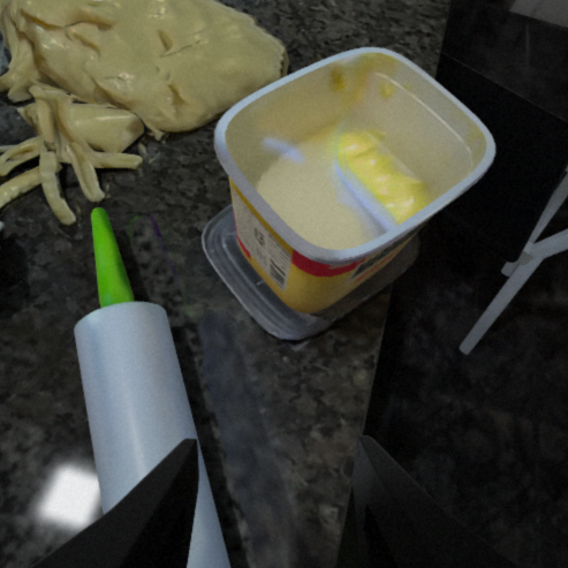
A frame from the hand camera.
(1) The dough strip seen at column 47, row 164 from the clear plastic tub lid seen at column 224, row 224, distance (inches)? Reply in plain English.
Solution: I get 4.8 inches.
(2) Need the farther of pixel column 118, row 426 and the dough strip seen at column 47, row 164 from the camera. Reply in plain English.
Solution: It's the dough strip seen at column 47, row 164.
(3) Give the depth of pixel column 249, row 51 relative to the camera. (Unit: inches) Reply in plain English.
Solution: Estimated at 13.5 inches.
(4) Depth check: which is nearer the camera, pixel column 385, row 369 or the yellow margarine tub seen at column 294, row 154? Reply in plain English.
Solution: The yellow margarine tub seen at column 294, row 154 is nearer.
(5) How far back from the lens is pixel column 205, row 257 (inches)? Reply in plain English.
Solution: Depth: 11.7 inches.
(6) Estimate how far from the lens the clear plastic tub lid seen at column 224, row 224 is. (Unit: inches) Reply in plain English.
Solution: Around 12.1 inches.
